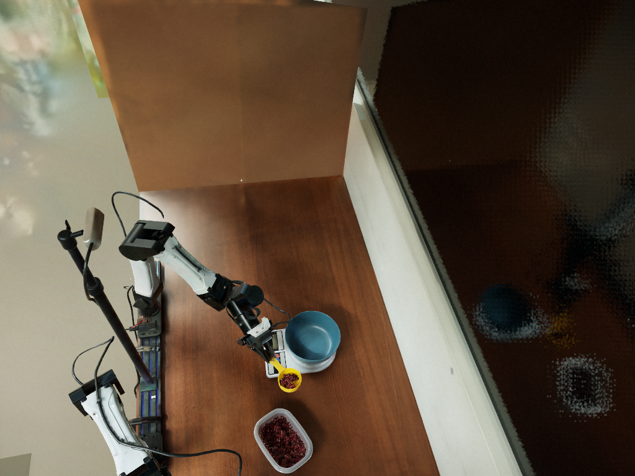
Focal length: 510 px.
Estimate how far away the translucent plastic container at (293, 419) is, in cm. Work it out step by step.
Physical size: about 16.2 cm
Edges: (266, 414), (300, 466)
Apparent size = sqrt((300 - 266)^2 + (466 - 414)^2) = 62 px
Depth = focal length * physical size / apparent size = 510 * 16.2 / 62 = 133.3 cm
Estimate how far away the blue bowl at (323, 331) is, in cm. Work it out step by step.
Physical size: about 17.0 cm
Edges: (293, 317), (331, 356)
Apparent size = sqrt((331 - 293)^2 + (356 - 317)^2) = 54 px
Depth = focal length * physical size / apparent size = 510 * 17.0 / 54 = 160.6 cm
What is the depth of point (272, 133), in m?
1.90
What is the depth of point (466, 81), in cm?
108.8
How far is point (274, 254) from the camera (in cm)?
184.5
